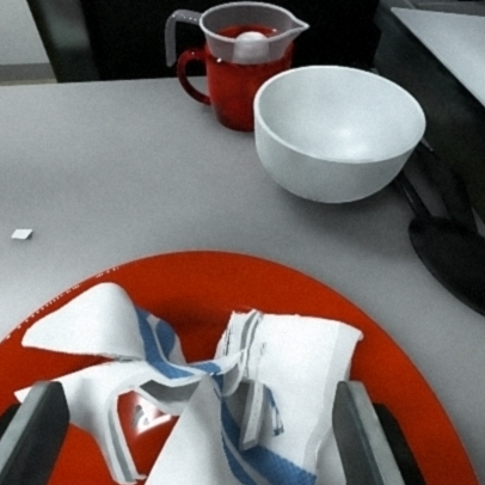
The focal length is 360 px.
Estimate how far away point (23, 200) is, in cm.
31.9
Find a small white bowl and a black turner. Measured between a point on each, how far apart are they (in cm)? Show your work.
Small white bowl: pixel (338, 148), depth ≈ 34.4 cm
Black turner: pixel (446, 180), depth ≈ 30.2 cm
Offset in the image plane ≈ 8.5 cm
Depth offset = 34.4 - 30.2 = 4.2 cm
Total distance = √(offset in the image plane² + depth offset²) = √(8.5² + 4.2²) = 9.5 cm
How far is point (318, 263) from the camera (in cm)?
27.7
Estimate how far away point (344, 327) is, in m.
0.159
